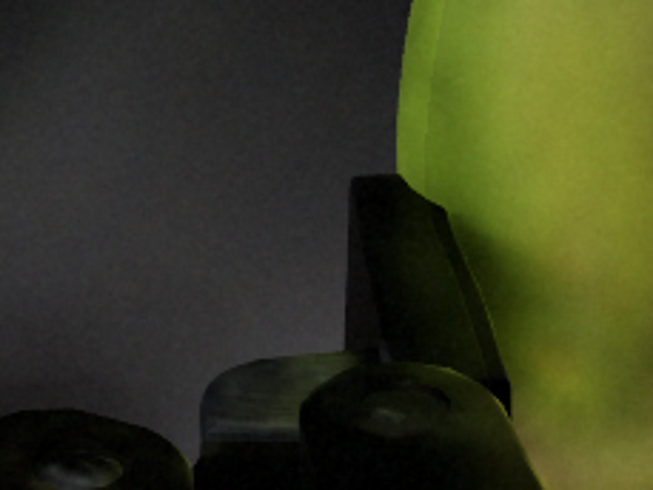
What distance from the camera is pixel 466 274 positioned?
148mm

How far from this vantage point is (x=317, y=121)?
25.8 centimetres

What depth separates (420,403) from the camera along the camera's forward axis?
12.6cm

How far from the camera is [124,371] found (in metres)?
0.264

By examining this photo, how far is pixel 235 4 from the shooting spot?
254 millimetres

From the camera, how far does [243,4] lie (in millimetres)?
254

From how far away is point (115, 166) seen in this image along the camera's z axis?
10.15 inches

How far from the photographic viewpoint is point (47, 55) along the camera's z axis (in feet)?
0.835

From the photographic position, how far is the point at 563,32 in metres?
0.154
